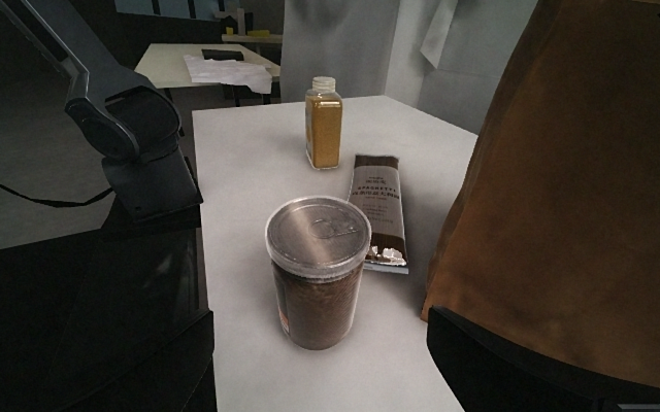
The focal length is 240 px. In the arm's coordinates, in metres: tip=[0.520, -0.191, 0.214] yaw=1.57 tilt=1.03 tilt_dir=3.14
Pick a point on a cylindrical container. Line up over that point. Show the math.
Cylindrical container: pixel (321, 228)
Spot straight below the gripper: (319, 402)
Gap right in the picture ~ -0.001 m
Gap up in the picture ~ 0.069 m
Picture right, in the arm's axes = (cos(yaw), sin(yaw)) = (cos(1.57), sin(1.57)) = (0.001, 1.000)
Picture up, in the arm's axes = (-sin(yaw), cos(yaw)) = (-1.000, 0.001)
Move = gap right * picture right + gap up * picture up = -0.001 * (0.001, 1.000) + 0.069 * (-1.000, 0.001) = (-0.069, -0.001) m
Goal = tip + move = (0.520, -0.191) + (-0.069, -0.001) = (0.451, -0.192) m
Distance to move = sqrt((-0.069)**2 + (-0.001)**2) = 0.069 m
Already lined up (within 0.02 m)? 0.069 >= 0.02, so no
